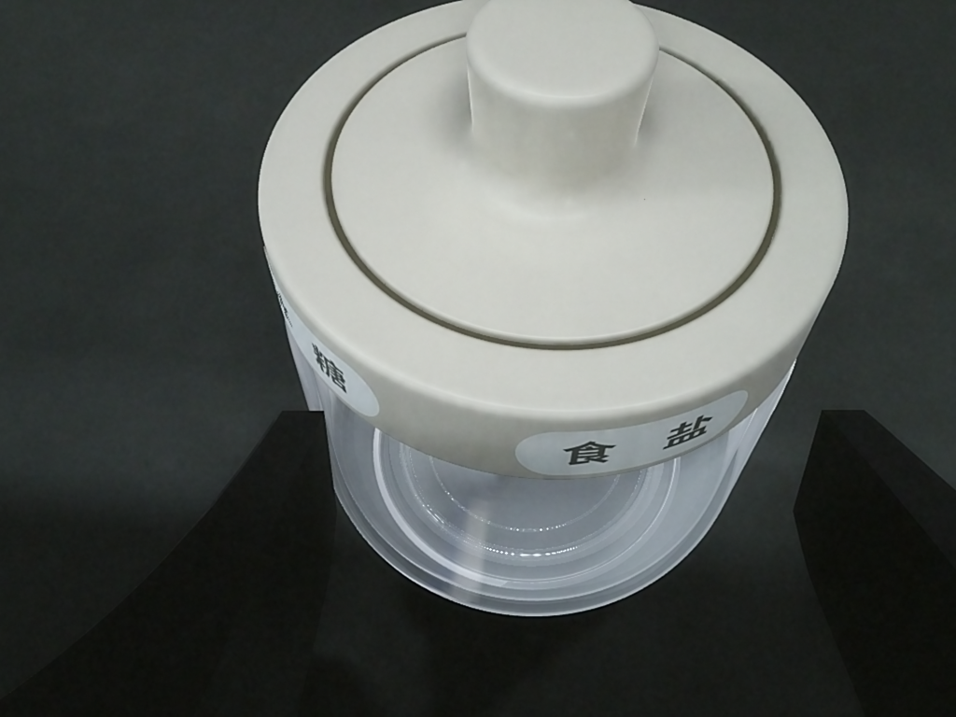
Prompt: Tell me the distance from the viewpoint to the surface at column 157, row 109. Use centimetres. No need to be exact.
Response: 25 cm

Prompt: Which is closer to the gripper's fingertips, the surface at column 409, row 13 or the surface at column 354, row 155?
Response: The surface at column 354, row 155

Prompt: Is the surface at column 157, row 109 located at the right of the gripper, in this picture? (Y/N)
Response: N

